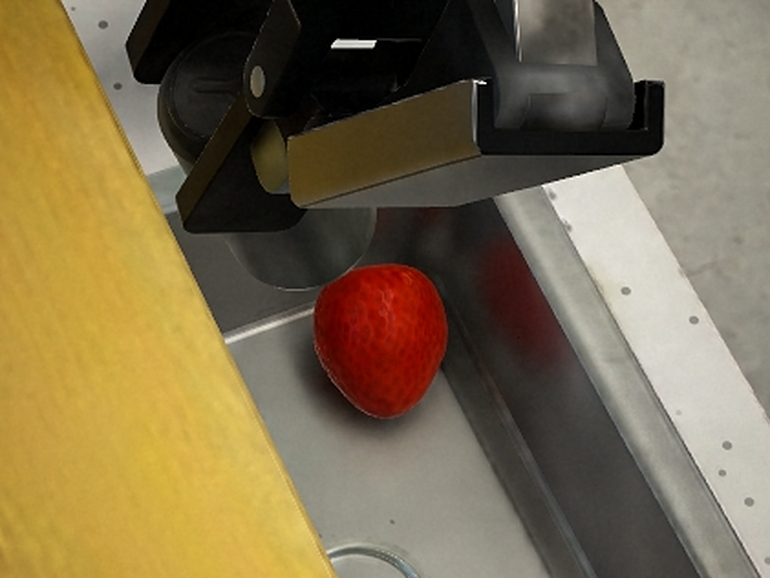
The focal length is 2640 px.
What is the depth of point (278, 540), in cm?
26.4
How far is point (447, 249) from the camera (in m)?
0.835
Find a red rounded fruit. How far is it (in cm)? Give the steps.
Pixel: (390, 304)
Edge pixels: (369, 266), (394, 416)
Apparent span = √((394 - 369)² + (416 - 266)²) = 152 px
Real span ≈ 4.7 cm
Depth = focal length · real span / apparent span = 2640 · 4.7 / 152 = 81.6 cm
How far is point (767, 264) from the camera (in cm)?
144.8
